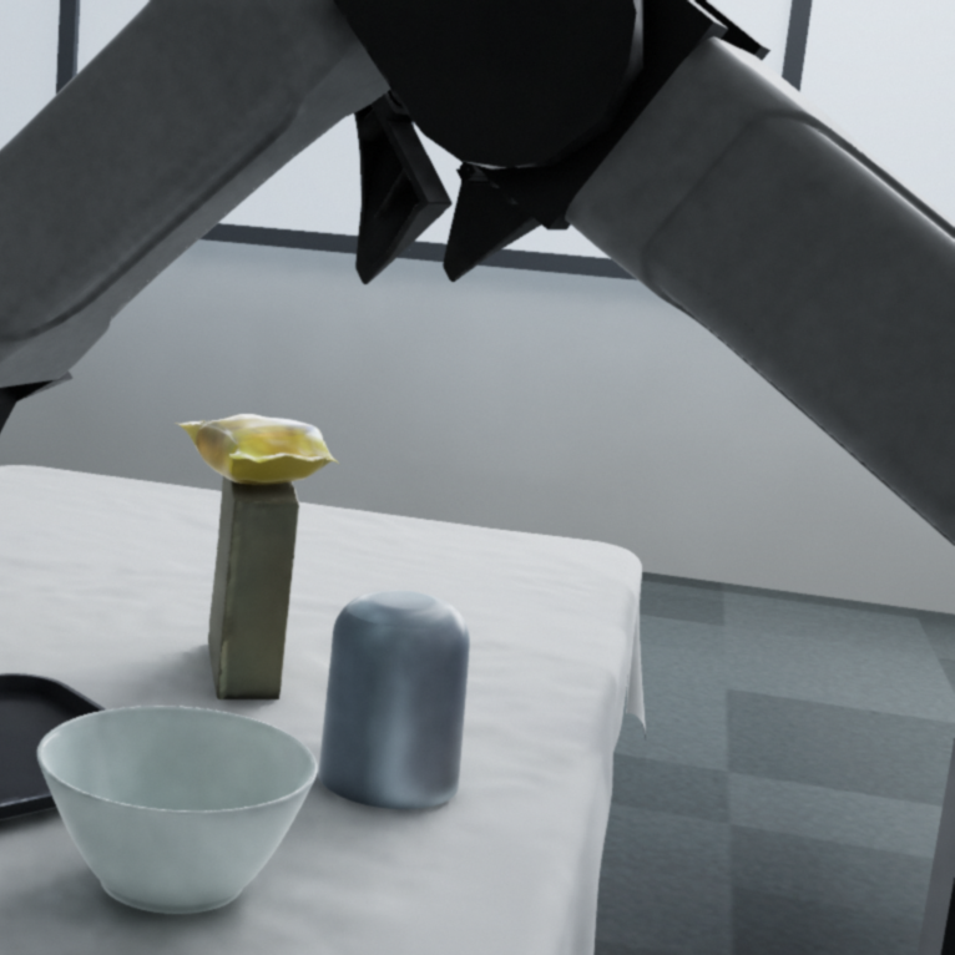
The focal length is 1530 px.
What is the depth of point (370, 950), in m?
0.613
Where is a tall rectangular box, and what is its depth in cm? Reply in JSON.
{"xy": [254, 625], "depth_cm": 87.6}
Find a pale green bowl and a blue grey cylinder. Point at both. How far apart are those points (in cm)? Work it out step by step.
Pale green bowl: pixel (197, 769), depth ≈ 69.7 cm
Blue grey cylinder: pixel (384, 744), depth ≈ 74.4 cm
Gap in the image plane ≈ 8.8 cm
Depth gap = 74.4 - 69.7 = 4.7 cm
Total distance = √(gap in the image plane² + depth gap²) = √(8.8² + 4.7²) = 10.0 cm
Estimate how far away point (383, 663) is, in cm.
73.9
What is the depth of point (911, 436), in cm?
35.7
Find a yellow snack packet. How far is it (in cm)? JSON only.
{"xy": [266, 448], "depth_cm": 85.7}
